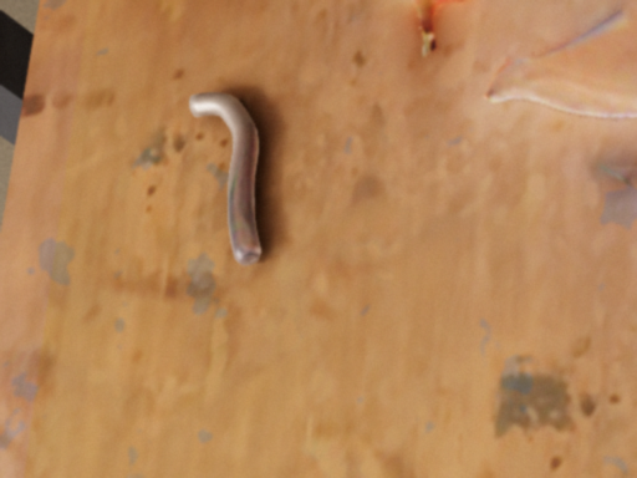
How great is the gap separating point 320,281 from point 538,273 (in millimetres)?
86

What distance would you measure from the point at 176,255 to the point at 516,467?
0.568 feet

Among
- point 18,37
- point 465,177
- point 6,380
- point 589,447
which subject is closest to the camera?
point 589,447

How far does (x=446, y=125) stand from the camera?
0.724 meters

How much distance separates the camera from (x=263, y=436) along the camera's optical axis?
71.2 centimetres

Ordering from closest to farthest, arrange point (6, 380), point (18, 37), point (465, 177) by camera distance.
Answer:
point (465, 177) < point (6, 380) < point (18, 37)

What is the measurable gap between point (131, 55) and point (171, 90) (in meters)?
0.029

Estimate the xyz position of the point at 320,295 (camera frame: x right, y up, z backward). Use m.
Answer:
(0.001, -0.021, -0.723)

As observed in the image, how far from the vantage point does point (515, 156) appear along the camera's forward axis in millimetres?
705

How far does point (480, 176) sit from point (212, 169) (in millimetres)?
116

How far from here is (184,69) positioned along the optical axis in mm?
794

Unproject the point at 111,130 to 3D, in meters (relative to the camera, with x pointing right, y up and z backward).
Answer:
(-0.084, 0.044, -0.801)

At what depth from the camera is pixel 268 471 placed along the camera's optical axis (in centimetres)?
70.6

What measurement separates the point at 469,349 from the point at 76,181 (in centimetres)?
19.9

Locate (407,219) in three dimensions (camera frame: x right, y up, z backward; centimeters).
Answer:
(3.2, 0.7, -71.7)

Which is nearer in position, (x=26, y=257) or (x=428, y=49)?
(x=428, y=49)

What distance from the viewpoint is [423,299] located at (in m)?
0.701

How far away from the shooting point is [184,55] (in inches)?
31.38

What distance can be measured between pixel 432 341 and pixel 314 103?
0.381 ft

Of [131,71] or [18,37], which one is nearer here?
[131,71]

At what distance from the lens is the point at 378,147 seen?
73.5cm

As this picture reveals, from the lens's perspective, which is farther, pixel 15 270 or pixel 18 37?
pixel 18 37

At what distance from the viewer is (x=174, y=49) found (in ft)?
2.628
